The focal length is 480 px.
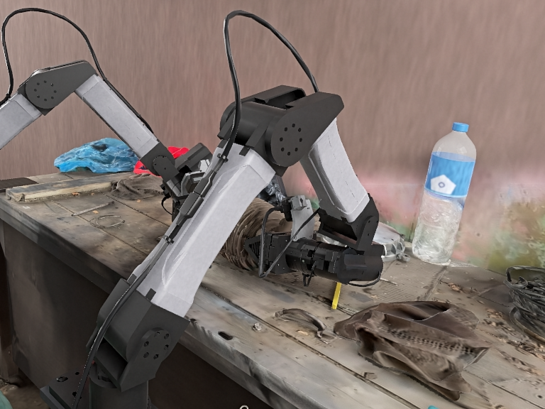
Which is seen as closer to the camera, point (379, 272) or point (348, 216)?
point (348, 216)

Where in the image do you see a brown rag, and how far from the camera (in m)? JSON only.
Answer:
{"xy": [394, 327], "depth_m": 0.758}

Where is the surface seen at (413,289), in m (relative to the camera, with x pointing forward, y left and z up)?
(0.934, -0.273, -0.165)

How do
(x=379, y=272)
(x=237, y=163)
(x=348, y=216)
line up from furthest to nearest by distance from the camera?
(x=379, y=272)
(x=348, y=216)
(x=237, y=163)

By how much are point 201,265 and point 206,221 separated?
0.171 feet

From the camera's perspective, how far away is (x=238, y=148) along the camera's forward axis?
54.0 cm

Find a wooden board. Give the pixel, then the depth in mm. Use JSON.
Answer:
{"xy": [52, 191], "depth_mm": 1194}

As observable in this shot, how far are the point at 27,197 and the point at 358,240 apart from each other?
839 millimetres

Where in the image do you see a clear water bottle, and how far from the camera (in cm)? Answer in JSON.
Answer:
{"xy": [436, 201], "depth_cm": 101.8}

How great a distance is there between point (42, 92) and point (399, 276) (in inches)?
30.06

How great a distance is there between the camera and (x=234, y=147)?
1.785 ft

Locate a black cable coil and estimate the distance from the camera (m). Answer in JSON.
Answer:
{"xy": [534, 310], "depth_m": 0.887}

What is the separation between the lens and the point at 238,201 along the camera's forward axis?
1.778ft

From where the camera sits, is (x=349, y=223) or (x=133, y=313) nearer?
(x=133, y=313)

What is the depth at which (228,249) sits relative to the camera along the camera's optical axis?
0.920m

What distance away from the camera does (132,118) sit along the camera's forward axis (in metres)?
0.957

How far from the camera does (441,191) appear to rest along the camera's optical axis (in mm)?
1008

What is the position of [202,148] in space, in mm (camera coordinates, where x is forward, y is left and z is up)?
(1040, 151, 122)

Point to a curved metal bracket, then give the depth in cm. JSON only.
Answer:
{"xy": [304, 314], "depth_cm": 76.9}

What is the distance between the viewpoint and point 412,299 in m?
0.895

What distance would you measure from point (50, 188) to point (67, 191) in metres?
0.038

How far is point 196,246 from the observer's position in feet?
1.707
